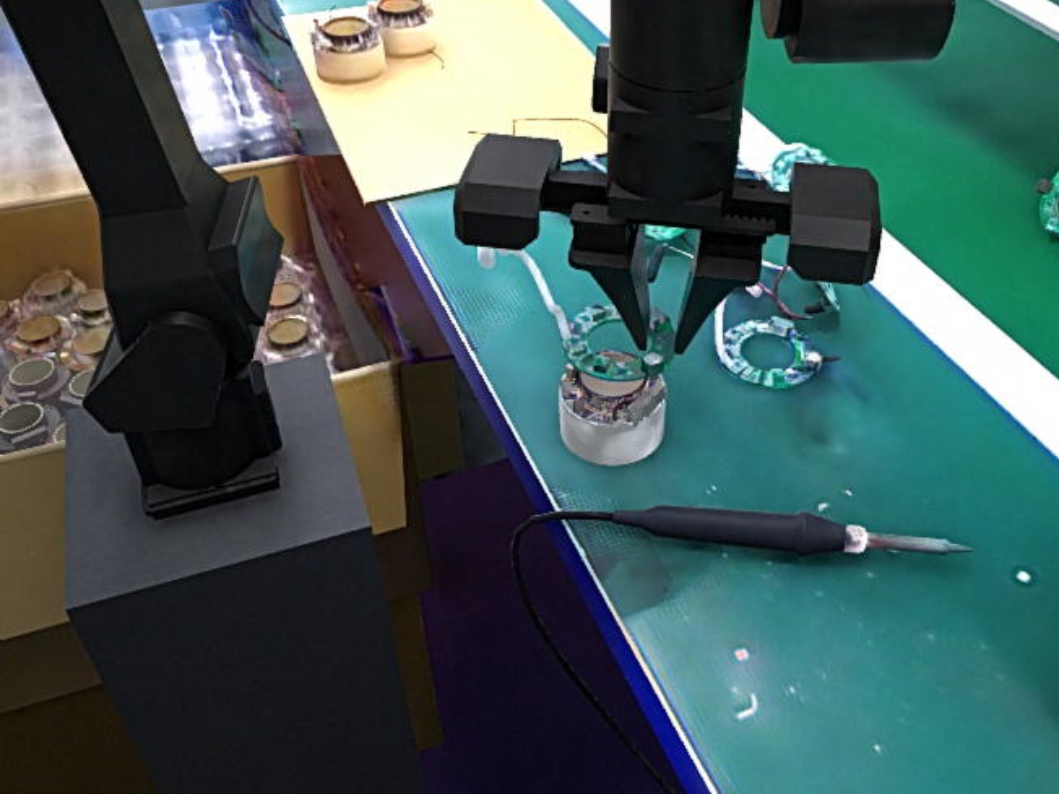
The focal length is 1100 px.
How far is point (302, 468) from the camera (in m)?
0.570
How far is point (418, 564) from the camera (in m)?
1.009
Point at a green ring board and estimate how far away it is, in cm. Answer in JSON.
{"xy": [640, 367], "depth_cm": 53.7}
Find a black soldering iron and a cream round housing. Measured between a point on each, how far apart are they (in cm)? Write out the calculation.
Black soldering iron: at (744, 531), depth ≈ 51.8 cm
Cream round housing: at (354, 62), depth ≈ 87.6 cm
Gap in the image plane ≈ 41.0 cm
Depth gap = 87.6 − 51.8 = 35.8 cm
Straight-line distance = √(gap in the image plane² + depth gap²) = √(41.0² + 35.8²) = 54.4 cm
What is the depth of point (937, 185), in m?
0.795
